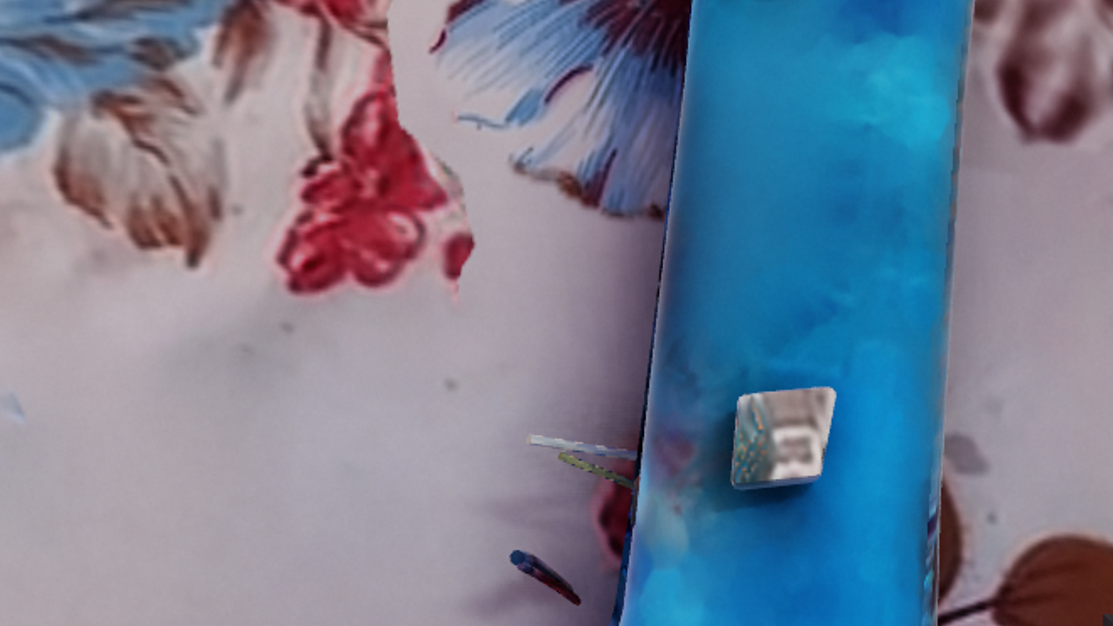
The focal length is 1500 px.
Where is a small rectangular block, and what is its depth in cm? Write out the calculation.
Location: (786, 437)
Opposite edges: (779, 485), (787, 390)
Apparent span = √((787 - 779)² + (485 - 390)²) = 95 px
Actual span ≈ 1.1 cm
Depth = focal length · actual span / apparent span = 1500 · 1.1 / 95 = 17.4 cm
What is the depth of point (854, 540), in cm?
17.0
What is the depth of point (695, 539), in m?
0.171
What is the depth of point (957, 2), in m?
0.191
